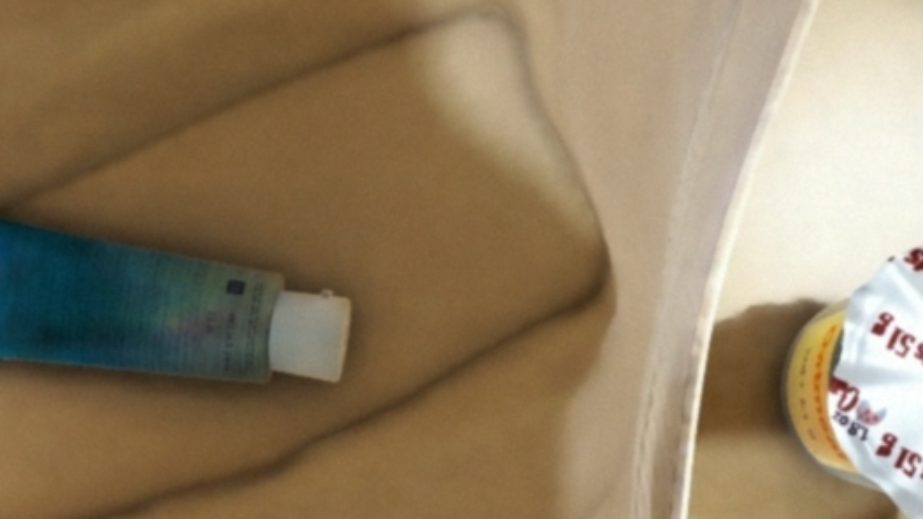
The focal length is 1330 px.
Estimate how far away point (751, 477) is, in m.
0.507
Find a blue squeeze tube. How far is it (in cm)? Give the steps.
Location: (207, 312)
Opposite edges: (111, 367), (123, 243)
Span in pixels = sqrt((123 - 111)**2 + (367 - 243)**2) = 125 px
Real span ~ 4.6 cm
Depth = focal length * real span / span in pixels = 1330 * 4.6 / 125 = 48.9 cm
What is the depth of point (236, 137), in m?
0.505
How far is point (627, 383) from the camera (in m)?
0.370
